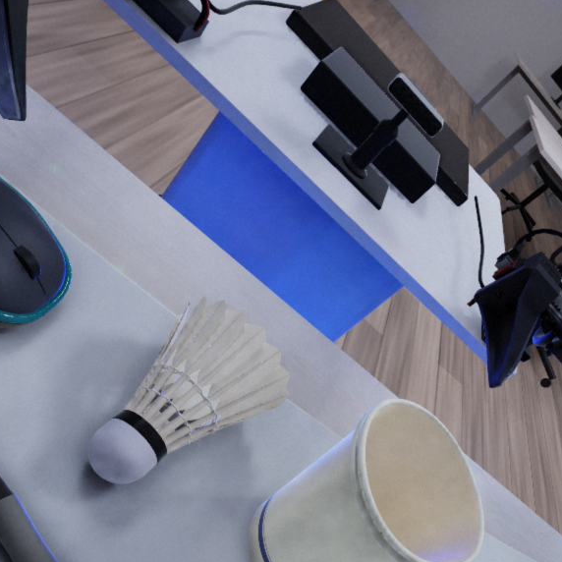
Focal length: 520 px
Please report the distance between the lens and the white badminton shuttlecock located at (196,354). I need it in millimetres. Answer in a sentence. -> The estimated depth of the white badminton shuttlecock located at (196,354) from the camera is 225 millimetres.
Estimate how far from the lens the white paper cup located at (421,514) is. I need it in millimetres. Answer in a sentence. -> In camera coordinates, the white paper cup located at (421,514) has a depth of 219 millimetres.
Find the distance between the spot at (116,184) and the camera. I need it in millimetres. Answer in a sentence. -> The scene depth at the spot at (116,184) is 420 millimetres.
I'm trying to figure out how much farther back the spot at (236,96) is than the spot at (43,363). Any idea? I need it in millimetres. Answer in a sentence. -> Seen from the camera, the spot at (236,96) lies further off than the spot at (43,363) by about 401 millimetres.
Quick one: depth of the spot at (228,179)? I need it in millimetres. Answer in a sentence. -> The spot at (228,179) is at a depth of 771 millimetres.
Could you check if the spot at (205,468) is closer to the camera than 500 millimetres? True or false? -> true
What's the depth to the spot at (347,286)? I need it in millimetres. Answer in a sentence. -> The spot at (347,286) lies at roughly 794 millimetres from the camera.
